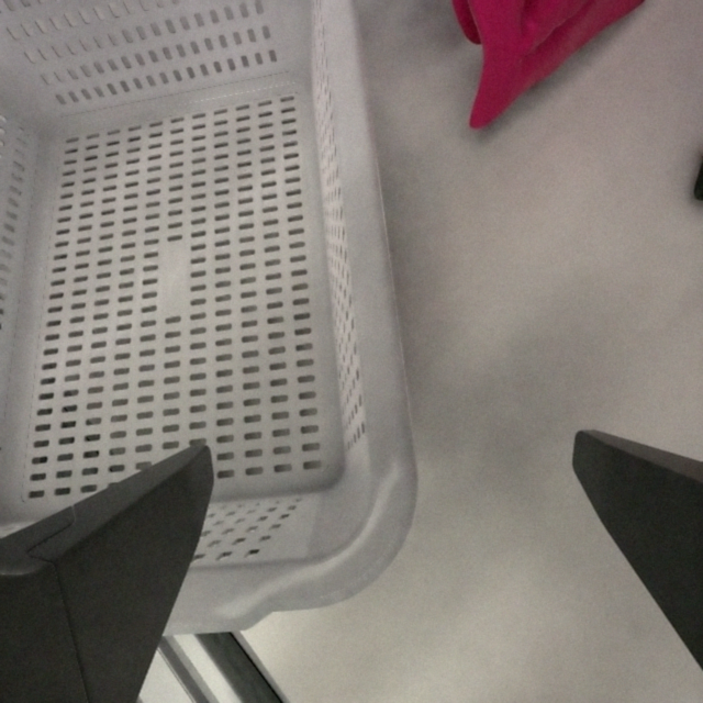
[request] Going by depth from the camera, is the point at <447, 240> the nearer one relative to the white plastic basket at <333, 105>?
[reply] No.
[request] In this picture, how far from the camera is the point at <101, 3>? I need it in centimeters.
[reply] 27.3 cm.
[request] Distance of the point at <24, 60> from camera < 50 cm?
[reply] Yes.
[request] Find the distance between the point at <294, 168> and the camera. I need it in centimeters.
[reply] 31.3 cm.
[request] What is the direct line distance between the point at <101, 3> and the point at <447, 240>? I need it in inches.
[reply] 9.8 in.
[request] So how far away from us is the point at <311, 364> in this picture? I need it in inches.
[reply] 10.8 in.
